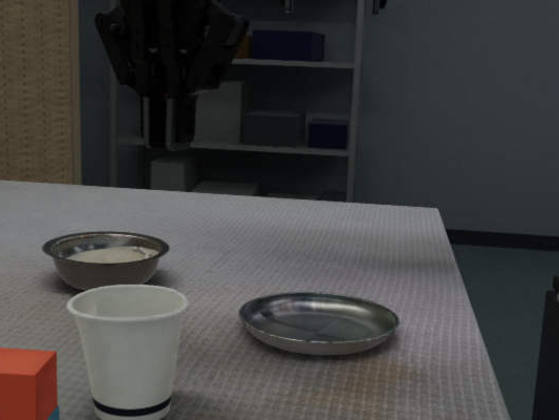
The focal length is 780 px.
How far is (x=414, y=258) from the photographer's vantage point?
3.241ft

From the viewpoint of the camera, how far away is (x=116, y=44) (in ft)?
1.90

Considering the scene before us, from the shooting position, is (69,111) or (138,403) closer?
(138,403)

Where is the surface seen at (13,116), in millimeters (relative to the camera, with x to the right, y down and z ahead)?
(-572, -201, 1665)

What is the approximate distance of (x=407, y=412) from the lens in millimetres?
557

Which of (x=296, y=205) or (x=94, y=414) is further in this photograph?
(x=296, y=205)

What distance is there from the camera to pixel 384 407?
0.56 meters

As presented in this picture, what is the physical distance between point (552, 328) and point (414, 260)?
0.639 ft

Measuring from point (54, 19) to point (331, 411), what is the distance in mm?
1441

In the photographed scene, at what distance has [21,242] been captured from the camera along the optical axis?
3.244 ft

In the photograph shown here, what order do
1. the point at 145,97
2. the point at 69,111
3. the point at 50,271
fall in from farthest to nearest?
the point at 69,111 → the point at 50,271 → the point at 145,97

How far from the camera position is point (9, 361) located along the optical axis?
44.2 cm

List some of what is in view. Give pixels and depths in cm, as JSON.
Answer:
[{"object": "white cup", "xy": [130, 327], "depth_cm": 49.1}, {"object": "silver plate", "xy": [325, 321], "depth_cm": 73.7}, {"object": "silver bowl", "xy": [69, 245], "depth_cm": 86.0}]

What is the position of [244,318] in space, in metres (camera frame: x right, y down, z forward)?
(-0.031, 0.099, 0.707)

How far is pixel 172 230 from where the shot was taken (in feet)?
3.57

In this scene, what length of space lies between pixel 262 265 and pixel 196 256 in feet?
0.28

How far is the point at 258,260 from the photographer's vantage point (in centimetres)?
94.6

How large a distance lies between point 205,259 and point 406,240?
0.992 ft
